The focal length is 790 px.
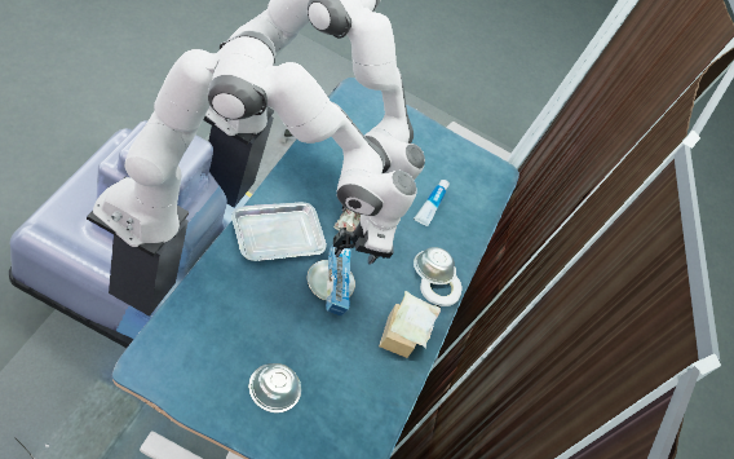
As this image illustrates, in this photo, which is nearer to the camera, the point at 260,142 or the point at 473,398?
the point at 473,398

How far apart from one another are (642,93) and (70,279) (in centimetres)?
171.9

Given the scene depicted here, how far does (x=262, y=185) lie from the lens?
2336 millimetres

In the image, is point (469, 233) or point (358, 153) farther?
point (469, 233)

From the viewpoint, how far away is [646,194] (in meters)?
1.42

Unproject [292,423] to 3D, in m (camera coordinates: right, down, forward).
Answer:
(-0.181, 0.471, 1.934)

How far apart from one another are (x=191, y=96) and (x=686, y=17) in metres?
1.18

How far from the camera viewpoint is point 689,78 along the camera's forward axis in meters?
1.81

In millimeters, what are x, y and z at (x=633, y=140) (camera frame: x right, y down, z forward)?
(674, -225, 1982)

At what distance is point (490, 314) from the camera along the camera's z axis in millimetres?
2233

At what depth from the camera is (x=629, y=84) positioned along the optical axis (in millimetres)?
2063

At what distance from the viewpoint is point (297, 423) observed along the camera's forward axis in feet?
6.36

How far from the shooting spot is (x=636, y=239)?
1.40m

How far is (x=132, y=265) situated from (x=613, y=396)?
54.65 inches

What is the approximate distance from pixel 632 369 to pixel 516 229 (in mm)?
1290

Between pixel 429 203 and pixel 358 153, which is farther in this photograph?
pixel 429 203

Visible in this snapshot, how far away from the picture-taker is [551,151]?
2466 millimetres
